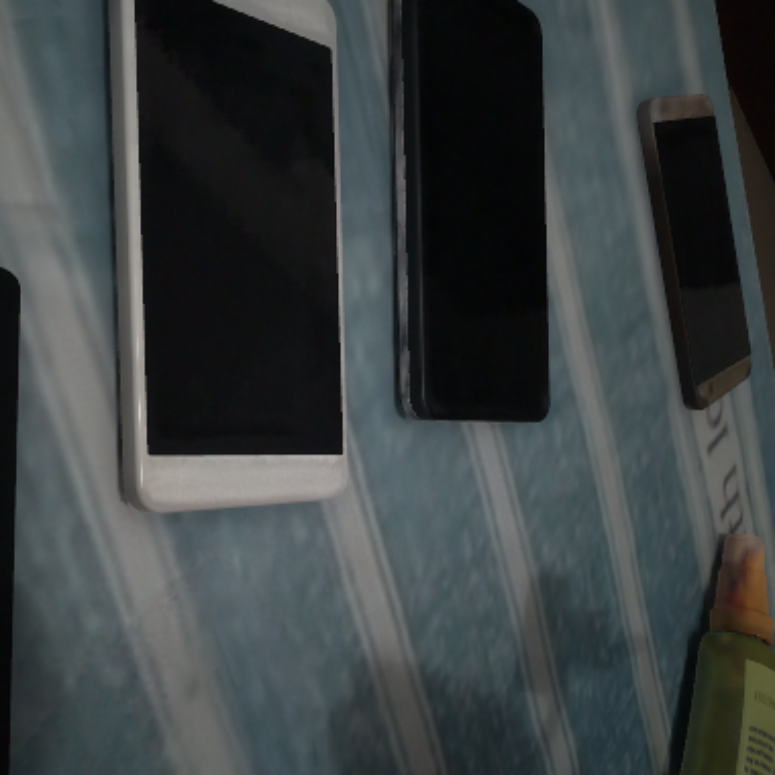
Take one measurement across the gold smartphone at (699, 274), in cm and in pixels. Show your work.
Physical size ~ 14.9 cm
Edge pixels: (672, 95), (719, 399)
Size in the image = sqrt((719 - 672)**2 + (399 - 95)**2) = 308 px
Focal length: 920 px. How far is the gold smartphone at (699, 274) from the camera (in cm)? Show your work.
Depth = focal length * physical size / size in the image = 920 * 14.9 / 308 = 44.5 cm
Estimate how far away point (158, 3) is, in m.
0.238
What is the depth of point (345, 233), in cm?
29.7
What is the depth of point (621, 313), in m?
0.413
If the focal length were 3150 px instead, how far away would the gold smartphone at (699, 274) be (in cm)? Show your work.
Depth = focal length * physical size / size in the image = 3150 * 14.9 / 308 = 152.4 cm
